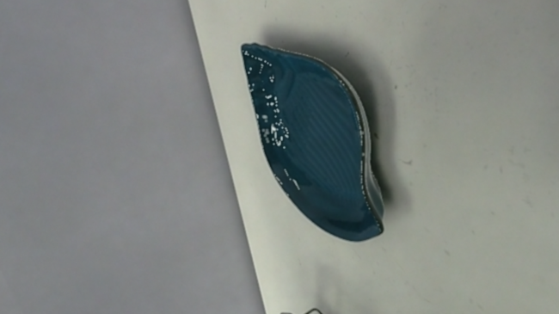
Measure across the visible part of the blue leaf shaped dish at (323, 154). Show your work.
Real size ≈ 16.6 cm
Edge pixels: (295, 52), (338, 238)
Apparent size = √((338 − 295)² + (238 − 52)²) = 191 px
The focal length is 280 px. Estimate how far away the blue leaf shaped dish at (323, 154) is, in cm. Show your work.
Distance from the camera = focal length × real size / apparent size = 280 × 16.6 / 191 = 24.3 cm
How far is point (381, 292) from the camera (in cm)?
26.5
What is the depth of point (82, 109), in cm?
44.6
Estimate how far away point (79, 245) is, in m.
0.469
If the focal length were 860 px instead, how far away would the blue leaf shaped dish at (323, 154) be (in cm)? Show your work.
Distance from the camera = focal length × real size / apparent size = 860 × 16.6 / 191 = 74.7 cm
